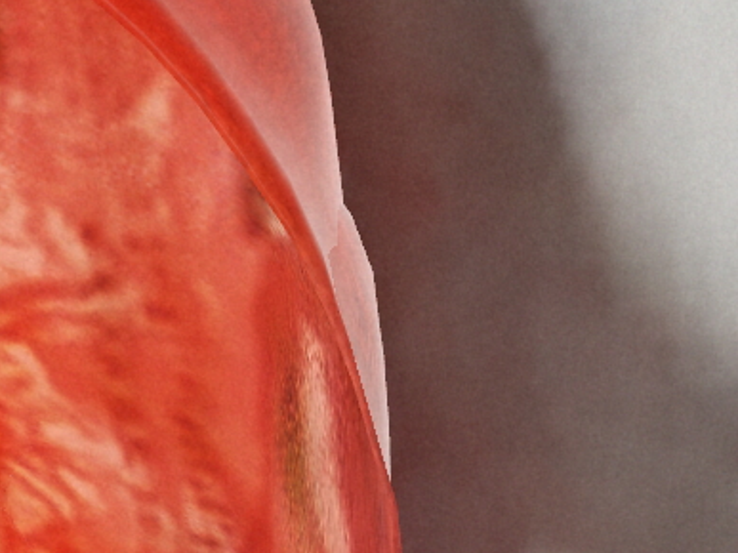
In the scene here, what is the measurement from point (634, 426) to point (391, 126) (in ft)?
0.211

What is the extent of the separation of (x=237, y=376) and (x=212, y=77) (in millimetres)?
101

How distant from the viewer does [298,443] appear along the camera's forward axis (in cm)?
12.6

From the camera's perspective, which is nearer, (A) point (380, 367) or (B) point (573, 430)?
(A) point (380, 367)

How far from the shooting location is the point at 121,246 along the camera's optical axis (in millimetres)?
163

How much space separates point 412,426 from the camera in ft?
0.509

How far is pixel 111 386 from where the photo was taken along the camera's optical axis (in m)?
0.175

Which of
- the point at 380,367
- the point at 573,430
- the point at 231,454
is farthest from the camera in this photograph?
the point at 231,454

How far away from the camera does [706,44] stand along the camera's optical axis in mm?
117

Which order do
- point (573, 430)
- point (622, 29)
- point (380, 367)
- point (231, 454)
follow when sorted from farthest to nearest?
1. point (231, 454)
2. point (573, 430)
3. point (622, 29)
4. point (380, 367)

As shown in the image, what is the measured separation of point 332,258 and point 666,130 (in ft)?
0.228

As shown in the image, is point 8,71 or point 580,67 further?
point 8,71

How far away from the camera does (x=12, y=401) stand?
0.616ft

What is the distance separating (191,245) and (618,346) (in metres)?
0.077

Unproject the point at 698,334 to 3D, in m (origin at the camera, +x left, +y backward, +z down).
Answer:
(-0.052, -0.130, 0.009)

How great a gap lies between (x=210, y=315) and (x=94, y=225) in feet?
0.097

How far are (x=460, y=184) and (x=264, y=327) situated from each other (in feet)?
0.140

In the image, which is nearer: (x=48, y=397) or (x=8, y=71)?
(x=8, y=71)

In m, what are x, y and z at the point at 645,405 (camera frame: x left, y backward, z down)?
(-0.046, -0.137, 0.021)

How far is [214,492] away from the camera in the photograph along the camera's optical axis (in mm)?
170

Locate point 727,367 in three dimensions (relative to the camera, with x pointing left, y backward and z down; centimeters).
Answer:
(-5.6, -13.0, 1.4)

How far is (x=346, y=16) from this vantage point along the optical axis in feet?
0.444

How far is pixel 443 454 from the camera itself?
155 millimetres
